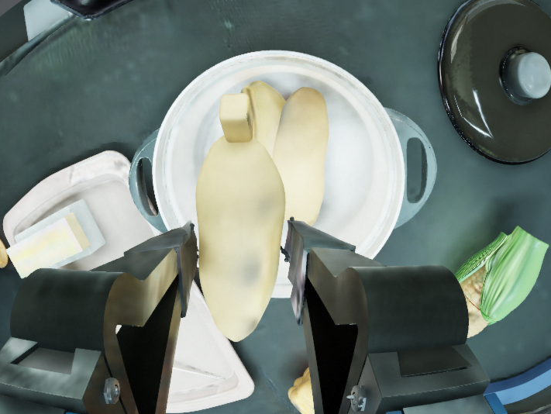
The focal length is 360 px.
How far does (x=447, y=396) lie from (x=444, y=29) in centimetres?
20.1

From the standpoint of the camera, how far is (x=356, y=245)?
6.89 inches

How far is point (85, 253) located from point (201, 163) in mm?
103

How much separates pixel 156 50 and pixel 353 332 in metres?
0.192

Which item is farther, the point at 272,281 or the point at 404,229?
the point at 404,229

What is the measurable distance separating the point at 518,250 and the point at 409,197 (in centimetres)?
7.7

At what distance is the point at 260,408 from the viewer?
0.906ft

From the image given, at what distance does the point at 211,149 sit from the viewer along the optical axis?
109mm

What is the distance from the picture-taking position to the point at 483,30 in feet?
0.543

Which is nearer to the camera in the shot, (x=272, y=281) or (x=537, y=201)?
(x=272, y=281)

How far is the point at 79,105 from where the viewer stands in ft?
0.690

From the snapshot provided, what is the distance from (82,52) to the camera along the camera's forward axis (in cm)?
19.9

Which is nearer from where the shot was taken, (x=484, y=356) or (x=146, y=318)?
(x=146, y=318)

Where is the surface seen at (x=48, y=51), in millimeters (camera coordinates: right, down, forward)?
(-161, -110, 199)

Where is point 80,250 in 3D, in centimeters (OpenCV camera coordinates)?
(-12.4, 2.9, 20.3)

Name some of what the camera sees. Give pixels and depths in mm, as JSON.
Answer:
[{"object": "dark pot lid", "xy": [490, 46], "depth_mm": 167}, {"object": "toy corn leaf", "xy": [467, 270], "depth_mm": 198}, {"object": "banana", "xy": [235, 253], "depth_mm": 116}]

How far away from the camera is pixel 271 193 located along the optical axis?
0.369ft

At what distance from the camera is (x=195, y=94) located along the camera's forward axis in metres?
0.155
